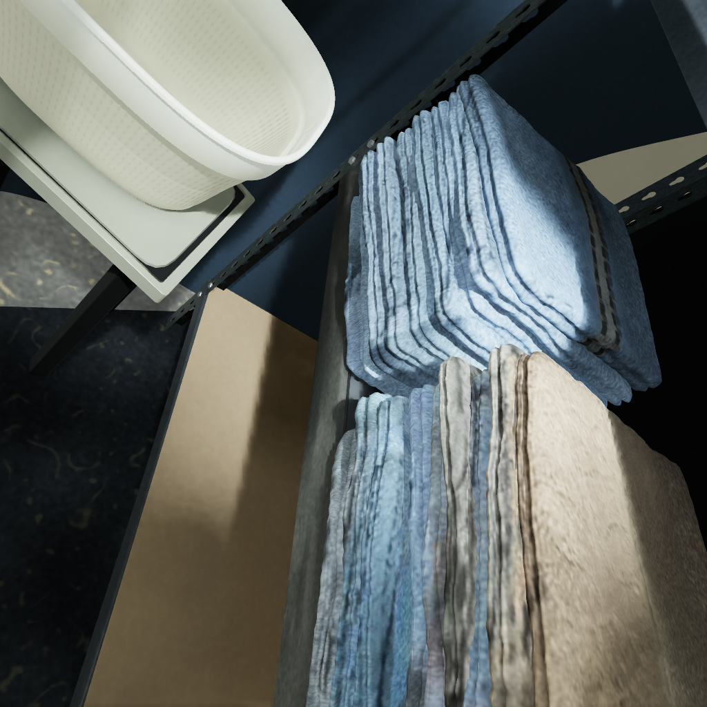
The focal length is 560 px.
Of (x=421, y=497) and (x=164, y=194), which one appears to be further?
(x=164, y=194)

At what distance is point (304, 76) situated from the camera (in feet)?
2.424

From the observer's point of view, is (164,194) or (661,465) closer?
(661,465)

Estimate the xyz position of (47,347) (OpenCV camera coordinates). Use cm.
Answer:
(-47.7, -0.9, 87.5)

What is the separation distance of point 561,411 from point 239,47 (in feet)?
2.153

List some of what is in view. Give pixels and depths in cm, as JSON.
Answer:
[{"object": "folded blue towel", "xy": [443, 278], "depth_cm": 46.1}]

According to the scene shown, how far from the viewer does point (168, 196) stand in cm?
66.3

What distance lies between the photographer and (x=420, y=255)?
0.503 metres

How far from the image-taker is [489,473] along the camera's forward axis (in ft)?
1.091

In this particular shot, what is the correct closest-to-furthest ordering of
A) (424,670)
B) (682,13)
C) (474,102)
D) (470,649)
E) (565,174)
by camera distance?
1. (470,649)
2. (424,670)
3. (682,13)
4. (474,102)
5. (565,174)

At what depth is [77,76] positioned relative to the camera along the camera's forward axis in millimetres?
546

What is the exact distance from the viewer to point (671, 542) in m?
0.414

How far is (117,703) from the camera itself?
702 mm

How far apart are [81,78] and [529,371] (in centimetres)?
50.5

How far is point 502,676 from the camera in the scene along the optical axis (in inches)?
10.32

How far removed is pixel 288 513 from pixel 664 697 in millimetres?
738

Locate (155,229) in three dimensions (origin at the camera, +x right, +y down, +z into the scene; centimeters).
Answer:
(-24.4, -15.2, 68.8)

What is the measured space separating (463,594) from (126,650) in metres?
0.607
